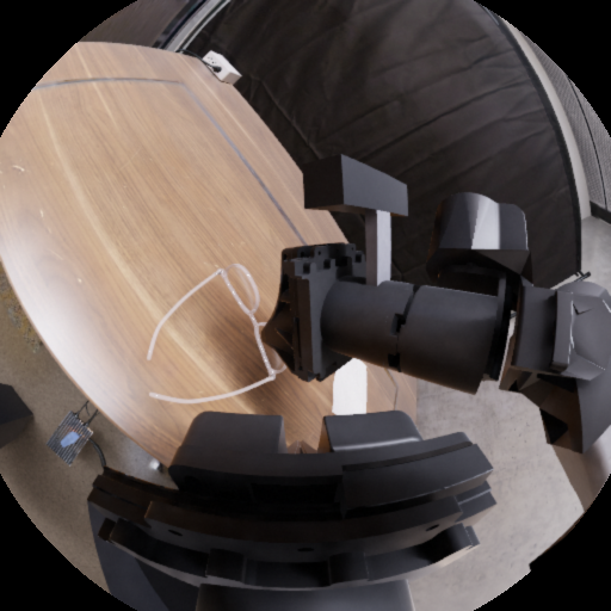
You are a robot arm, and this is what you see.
i need the depth for the point at (104, 265)
Round it.
7 inches
Can you tell how far the clear glasses at (272, 360) is from the camera? Round it.
10 inches
camera to the point at (211, 96) distance pls
Round it.
16 inches
Give me the range from the camera to the white power strip box at (215, 60). Round it.
17 inches
Need depth of the point at (325, 204) from the camera. Round it.
4 inches
Find the depth of the point at (344, 183). Round it.
4 inches
is the point at (152, 196) more distant from the lens than the point at (275, 164)
True or false?
false
what's the real distance the clear glasses at (272, 360) to the white power strip box at (215, 60)
Round it.
34 inches
